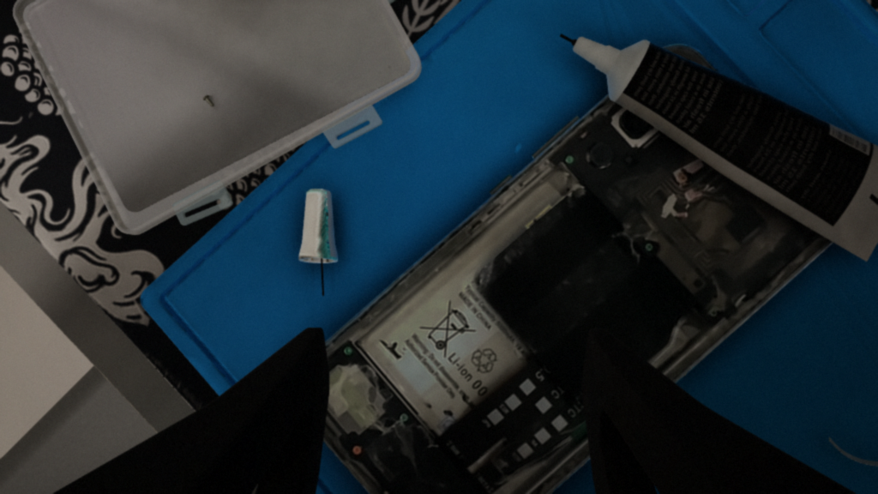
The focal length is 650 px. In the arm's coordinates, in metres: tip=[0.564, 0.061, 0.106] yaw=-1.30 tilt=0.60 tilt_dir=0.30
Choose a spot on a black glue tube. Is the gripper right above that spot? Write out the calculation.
Black glue tube: at (784, 155)
Spot straight below the gripper: (459, 325)
Gap right in the picture ≈ 0.089 m
Gap up in the picture ≈ 0.048 m
Picture right, in the arm's axes = (cos(yaw), sin(yaw)) = (cos(-1.30), sin(-1.30)) = (0.267, -0.964)
Picture up, in the arm's axes = (-sin(yaw), cos(yaw)) = (0.964, 0.267)
Move = gap right × picture right + gap up × picture up = 0.089 × (0.267, -0.964) + 0.048 × (0.964, 0.267) = (0.070, -0.073) m
Target = tip + move = (0.564, 0.061) + (0.070, -0.073) = (0.634, -0.012) m
Distance to move = √(0.070² + (-0.073)²) = 0.101 m
Lined up (within 0.02 m)? 0.101 ≥ 0.02, so no
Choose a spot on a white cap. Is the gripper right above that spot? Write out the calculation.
White cap: at (319, 251)
Spot straight below the gripper: (459, 325)
Gap right in the picture ≈ -0.042 m
Gap up in the picture ≈ 0.022 m
Picture right, in the arm's axes = (cos(yaw), sin(yaw)) = (cos(-1.30), sin(-1.30)) = (0.267, -0.964)
Picture up, in the arm's axes = (-sin(yaw), cos(yaw)) = (0.964, 0.267)
Move = gap right × picture right + gap up × picture up = -0.042 × (0.267, -0.964) + 0.022 × (0.964, 0.267) = (0.010, 0.046) m
Target = tip + move = (0.564, 0.061) + (0.010, 0.046) = (0.574, 0.107) m
Distance to move = √(0.010² + 0.046²) = 0.047 m
Lined up (within 0.02 m)? 0.047 ≥ 0.02, so no
